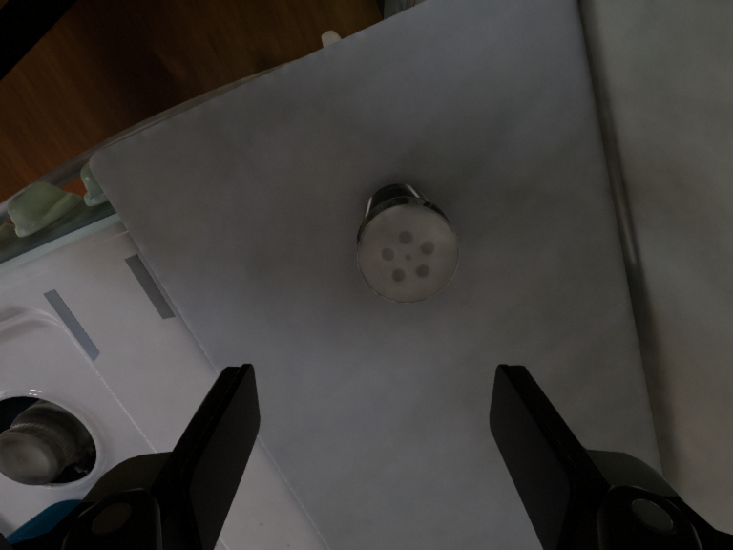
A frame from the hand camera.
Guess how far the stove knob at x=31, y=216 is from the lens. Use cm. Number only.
27.4
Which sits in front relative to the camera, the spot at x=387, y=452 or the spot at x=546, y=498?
spot at x=546, y=498
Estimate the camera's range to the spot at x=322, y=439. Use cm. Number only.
28.0
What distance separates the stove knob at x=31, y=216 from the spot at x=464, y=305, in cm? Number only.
33.2
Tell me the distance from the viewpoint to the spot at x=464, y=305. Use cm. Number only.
24.0
